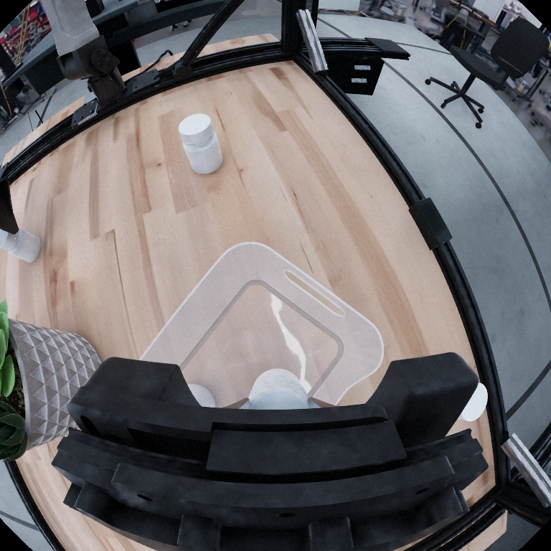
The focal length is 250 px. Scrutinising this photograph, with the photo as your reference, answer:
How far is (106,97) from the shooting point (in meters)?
0.312

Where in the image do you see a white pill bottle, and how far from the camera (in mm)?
(210, 155), 272 mm

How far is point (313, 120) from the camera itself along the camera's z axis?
330 millimetres

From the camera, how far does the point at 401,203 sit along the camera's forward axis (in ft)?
0.961

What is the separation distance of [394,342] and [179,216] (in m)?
0.287

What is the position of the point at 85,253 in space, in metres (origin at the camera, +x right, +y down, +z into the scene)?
(-0.255, -0.029, 0.273)

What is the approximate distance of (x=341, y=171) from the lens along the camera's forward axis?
30.4 cm

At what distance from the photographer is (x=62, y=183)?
307 mm

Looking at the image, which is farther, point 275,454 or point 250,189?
point 250,189

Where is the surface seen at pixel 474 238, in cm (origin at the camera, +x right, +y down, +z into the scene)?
(111.7, -20.7, 110.3)

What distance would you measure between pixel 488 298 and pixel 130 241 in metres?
1.523

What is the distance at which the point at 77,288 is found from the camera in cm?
26.0

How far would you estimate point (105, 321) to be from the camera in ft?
0.821

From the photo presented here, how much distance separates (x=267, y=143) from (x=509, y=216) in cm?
181.0

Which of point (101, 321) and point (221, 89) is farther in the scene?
point (221, 89)

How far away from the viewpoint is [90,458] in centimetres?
2.8

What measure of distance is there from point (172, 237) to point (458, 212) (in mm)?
1480
